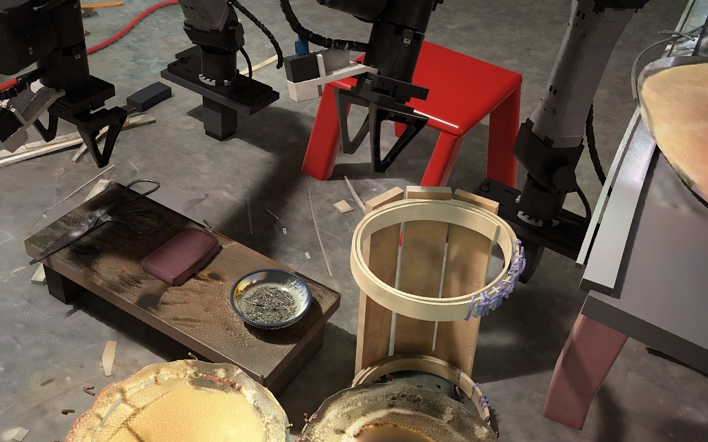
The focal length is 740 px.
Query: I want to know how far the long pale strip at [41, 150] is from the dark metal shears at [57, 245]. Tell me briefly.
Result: Estimated: 0.393 meters.
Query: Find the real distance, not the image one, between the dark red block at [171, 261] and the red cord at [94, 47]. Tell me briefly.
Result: Somewhere around 0.857 meters.
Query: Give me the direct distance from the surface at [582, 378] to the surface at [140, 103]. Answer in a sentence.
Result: It comes to 0.969 meters.
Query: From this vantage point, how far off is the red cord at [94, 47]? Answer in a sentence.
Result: It's about 1.613 meters away.
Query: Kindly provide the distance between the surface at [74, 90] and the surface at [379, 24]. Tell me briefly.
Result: About 0.365 meters.
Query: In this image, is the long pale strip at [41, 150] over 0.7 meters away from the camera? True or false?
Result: true
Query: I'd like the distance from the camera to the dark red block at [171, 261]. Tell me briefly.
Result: 0.950 meters or so.
